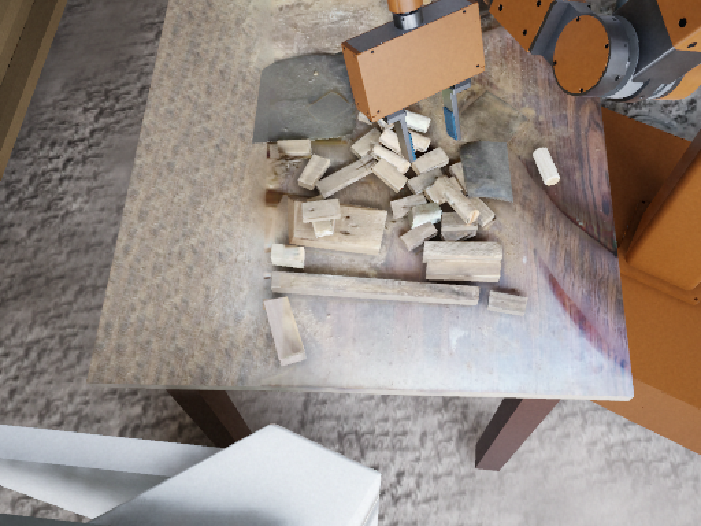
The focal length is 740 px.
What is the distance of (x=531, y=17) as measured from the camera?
594 millimetres

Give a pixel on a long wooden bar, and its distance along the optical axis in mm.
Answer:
[326, 289], 913 mm

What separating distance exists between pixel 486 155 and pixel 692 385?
0.671m

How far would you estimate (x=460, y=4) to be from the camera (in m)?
0.841

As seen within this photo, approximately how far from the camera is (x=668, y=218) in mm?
1271

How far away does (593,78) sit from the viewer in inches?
21.96

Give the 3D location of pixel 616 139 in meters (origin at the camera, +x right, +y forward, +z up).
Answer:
(0.576, 1.591, 0.268)

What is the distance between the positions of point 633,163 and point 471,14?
2.820 feet

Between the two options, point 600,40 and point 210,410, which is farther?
point 210,410

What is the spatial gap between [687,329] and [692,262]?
5.57 inches

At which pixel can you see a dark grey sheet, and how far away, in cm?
(307, 91), 106.8 cm

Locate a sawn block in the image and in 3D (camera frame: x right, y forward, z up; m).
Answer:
[441,252], at (0.114, 0.925, 0.013)

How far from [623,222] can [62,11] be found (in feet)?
5.433

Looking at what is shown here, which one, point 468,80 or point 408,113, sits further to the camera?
point 408,113

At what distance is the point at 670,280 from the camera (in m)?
1.419

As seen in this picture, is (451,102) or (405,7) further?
(451,102)

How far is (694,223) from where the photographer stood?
1249 mm

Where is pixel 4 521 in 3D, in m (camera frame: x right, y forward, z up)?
(-0.326, 0.693, -0.243)

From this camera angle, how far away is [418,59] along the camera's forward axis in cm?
84.4

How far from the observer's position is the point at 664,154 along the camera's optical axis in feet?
5.155
